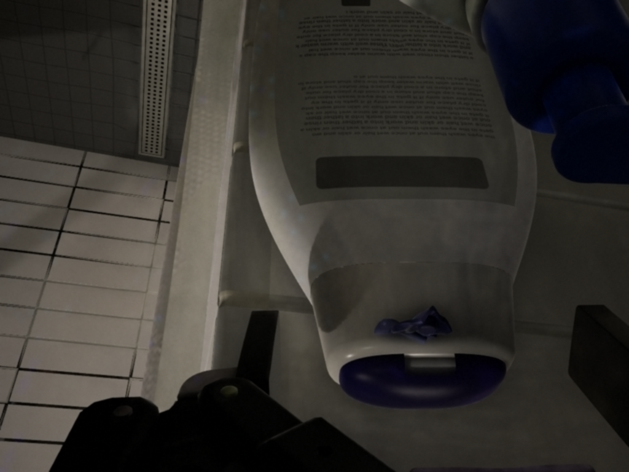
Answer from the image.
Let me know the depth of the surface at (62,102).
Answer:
5.0 feet
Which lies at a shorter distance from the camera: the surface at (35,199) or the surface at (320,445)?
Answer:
the surface at (320,445)
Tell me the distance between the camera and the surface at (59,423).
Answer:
3.9 feet
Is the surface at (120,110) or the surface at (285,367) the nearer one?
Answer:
the surface at (285,367)
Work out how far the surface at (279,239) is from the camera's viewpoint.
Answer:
0.6 feet
